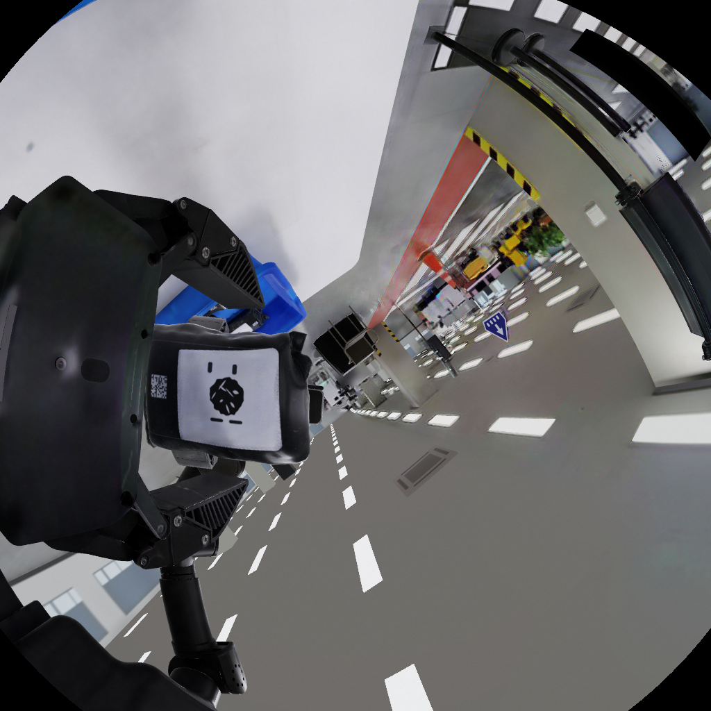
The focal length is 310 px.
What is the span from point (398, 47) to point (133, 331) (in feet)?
1.339

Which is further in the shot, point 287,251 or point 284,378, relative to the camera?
point 287,251

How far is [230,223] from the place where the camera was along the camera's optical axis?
36.5cm

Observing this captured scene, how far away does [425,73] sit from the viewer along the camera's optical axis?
111.7 centimetres

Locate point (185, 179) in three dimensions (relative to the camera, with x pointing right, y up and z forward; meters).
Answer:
(-0.176, 0.182, 0.249)

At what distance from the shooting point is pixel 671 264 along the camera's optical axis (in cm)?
72.4

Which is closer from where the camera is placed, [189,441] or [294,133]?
[189,441]

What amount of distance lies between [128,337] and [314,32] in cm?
31.4

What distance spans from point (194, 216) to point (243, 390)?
98 millimetres

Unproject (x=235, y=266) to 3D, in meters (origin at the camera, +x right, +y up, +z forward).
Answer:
(-0.059, 0.043, 0.138)

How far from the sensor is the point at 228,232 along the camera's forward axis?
0.128 meters

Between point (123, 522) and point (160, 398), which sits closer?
point (123, 522)

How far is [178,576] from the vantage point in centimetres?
40.8

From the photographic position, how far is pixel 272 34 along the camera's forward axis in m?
0.154

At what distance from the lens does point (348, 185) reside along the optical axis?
0.473 m

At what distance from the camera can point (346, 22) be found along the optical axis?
0.568 feet

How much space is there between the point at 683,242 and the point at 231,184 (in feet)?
5.047
